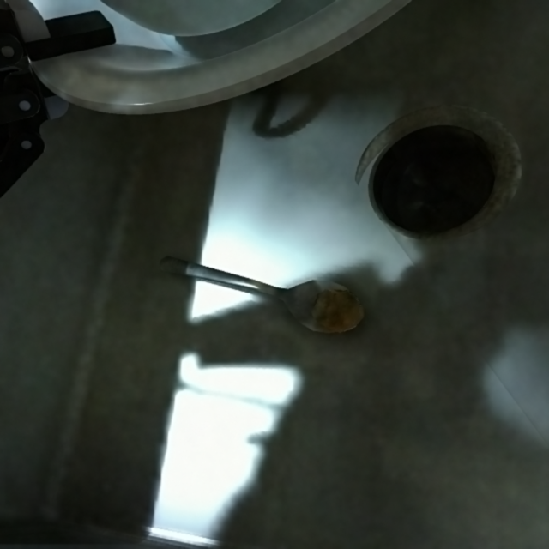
| the spoon at <330, 302> z-depth | 32.8 cm. |
| straight-line distance the spot at pixel <169, 62> to the spoon at <330, 302> | 17.7 cm. |
| the spot at pixel <160, 58> depth | 22.7 cm. |
